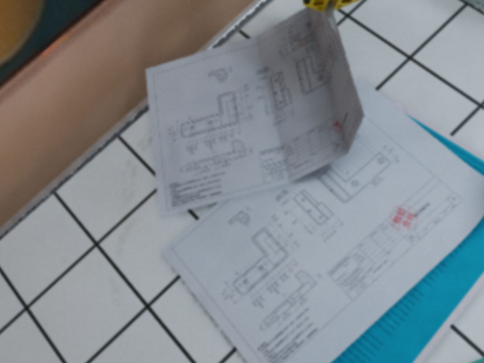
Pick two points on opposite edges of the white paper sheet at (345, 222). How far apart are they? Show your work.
Physical size ≈ 29.7 cm
Edge pixels: (222, 329), (440, 141)
Size in the image = sqrt((440 - 222)^2 + (329 - 141)^2) = 288 px
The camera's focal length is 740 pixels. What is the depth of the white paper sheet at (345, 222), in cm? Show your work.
Depth = focal length * physical size / size in the image = 740 * 29.7 / 288 = 76.3 cm
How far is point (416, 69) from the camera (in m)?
0.834
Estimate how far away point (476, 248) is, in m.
0.711
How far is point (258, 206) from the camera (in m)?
0.792
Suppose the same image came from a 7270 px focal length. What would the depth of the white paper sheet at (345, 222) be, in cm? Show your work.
Depth = focal length * physical size / size in the image = 7270 * 29.7 / 288 = 749.7 cm
